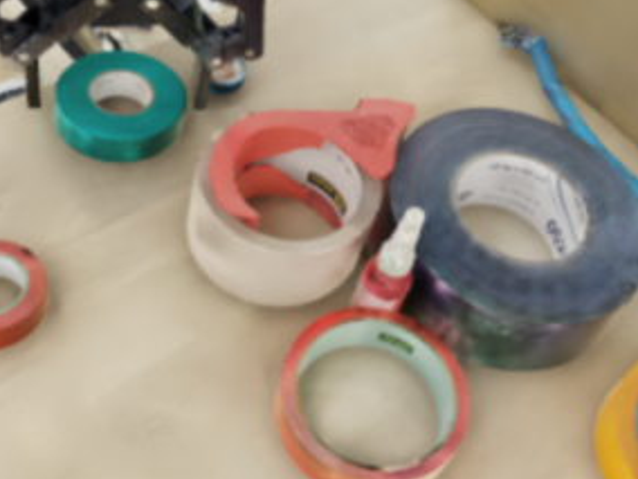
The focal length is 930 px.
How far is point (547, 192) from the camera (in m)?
0.557
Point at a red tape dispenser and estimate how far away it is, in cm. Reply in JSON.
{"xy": [261, 131], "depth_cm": 49.7}
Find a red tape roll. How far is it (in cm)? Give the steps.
Position in the image: (342, 477)
Edge pixels: (287, 349), (450, 458)
Apparent span = sqrt((450 - 287)**2 + (458 - 349)**2) = 196 px
Physical span ~ 9.2 cm
Distance = focal length * physical span / apparent span = 930 * 9.2 / 196 = 43.7 cm
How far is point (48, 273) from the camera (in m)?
0.476
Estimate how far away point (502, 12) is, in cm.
69.3
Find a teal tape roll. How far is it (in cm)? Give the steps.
Position in the image: (149, 73)
Edge pixels: (54, 105), (185, 105)
Apparent span = 185 - 54 = 131 px
Physical span ~ 7.3 cm
Distance = focal length * physical span / apparent span = 930 * 7.3 / 131 = 51.8 cm
